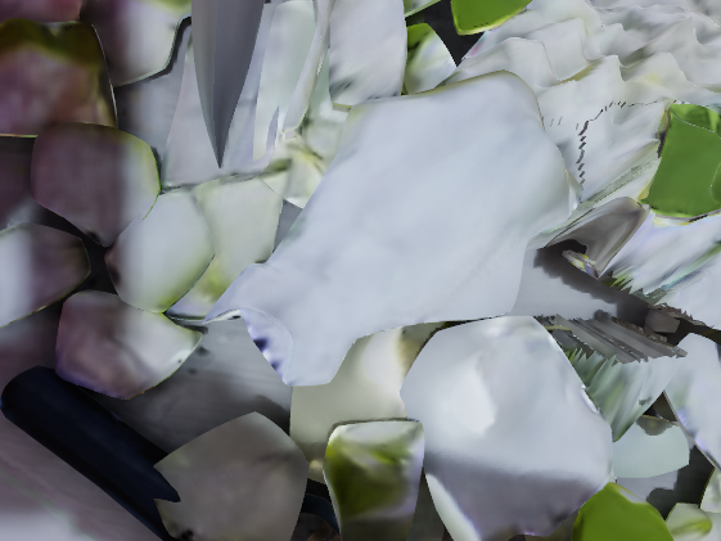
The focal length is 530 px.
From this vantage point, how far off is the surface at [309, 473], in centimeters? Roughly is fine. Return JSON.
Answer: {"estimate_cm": 18}
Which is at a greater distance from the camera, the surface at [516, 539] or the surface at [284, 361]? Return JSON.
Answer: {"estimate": "surface at [516, 539]"}
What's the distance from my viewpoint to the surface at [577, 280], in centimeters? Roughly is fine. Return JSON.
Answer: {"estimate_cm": 19}
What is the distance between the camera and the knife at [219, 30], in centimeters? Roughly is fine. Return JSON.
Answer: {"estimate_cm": 17}
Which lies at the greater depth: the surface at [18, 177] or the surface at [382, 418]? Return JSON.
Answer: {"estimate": "surface at [18, 177]"}
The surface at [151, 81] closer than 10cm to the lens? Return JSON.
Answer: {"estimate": false}
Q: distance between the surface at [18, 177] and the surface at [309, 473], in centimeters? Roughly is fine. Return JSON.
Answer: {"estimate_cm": 15}
